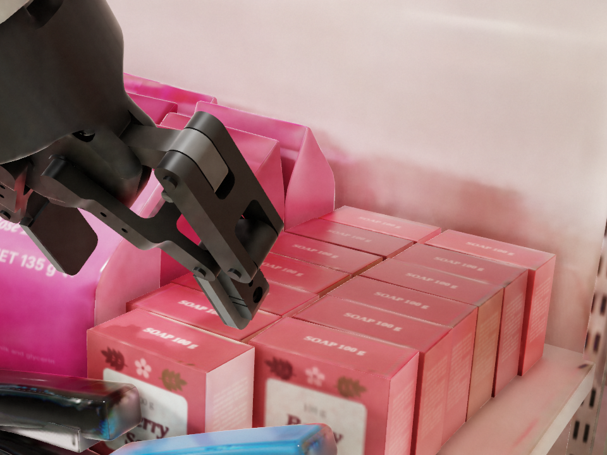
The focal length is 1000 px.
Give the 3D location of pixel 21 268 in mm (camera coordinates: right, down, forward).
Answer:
(-138, 20, 490)

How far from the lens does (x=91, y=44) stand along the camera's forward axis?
0.301m

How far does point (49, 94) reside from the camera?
294 millimetres

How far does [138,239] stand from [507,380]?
30.4cm

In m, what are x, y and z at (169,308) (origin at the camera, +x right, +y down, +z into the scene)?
(-0.066, 0.040, 0.494)

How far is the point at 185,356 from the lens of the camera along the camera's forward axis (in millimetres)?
444

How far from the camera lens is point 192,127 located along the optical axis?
31.0cm

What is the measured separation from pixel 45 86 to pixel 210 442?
0.180 m

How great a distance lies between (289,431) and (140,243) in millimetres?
104

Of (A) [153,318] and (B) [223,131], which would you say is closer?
(B) [223,131]

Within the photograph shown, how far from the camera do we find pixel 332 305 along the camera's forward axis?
19.93 inches

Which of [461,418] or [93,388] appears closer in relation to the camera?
[93,388]

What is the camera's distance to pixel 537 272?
0.574m

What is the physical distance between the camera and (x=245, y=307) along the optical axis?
375 mm

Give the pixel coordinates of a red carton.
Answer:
[416, 274]

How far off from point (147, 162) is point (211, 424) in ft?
0.525

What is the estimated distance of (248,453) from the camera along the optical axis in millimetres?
392

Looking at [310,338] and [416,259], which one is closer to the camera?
[310,338]
